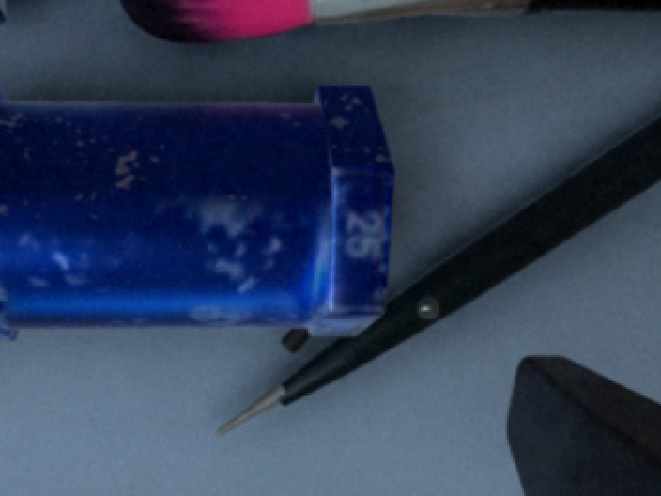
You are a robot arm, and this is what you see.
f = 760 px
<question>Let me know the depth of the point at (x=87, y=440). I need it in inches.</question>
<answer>Roughly 6.1in</answer>
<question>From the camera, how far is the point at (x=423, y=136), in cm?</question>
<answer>Roughly 15.0cm</answer>
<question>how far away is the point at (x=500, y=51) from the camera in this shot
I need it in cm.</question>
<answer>Roughly 14.8cm</answer>
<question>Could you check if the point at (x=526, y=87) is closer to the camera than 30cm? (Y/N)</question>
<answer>Y</answer>
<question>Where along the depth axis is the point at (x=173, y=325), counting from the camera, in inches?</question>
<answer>Roughly 4.7in</answer>
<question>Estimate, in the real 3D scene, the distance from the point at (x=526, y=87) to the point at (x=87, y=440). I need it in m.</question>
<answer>Roughly 0.113m</answer>
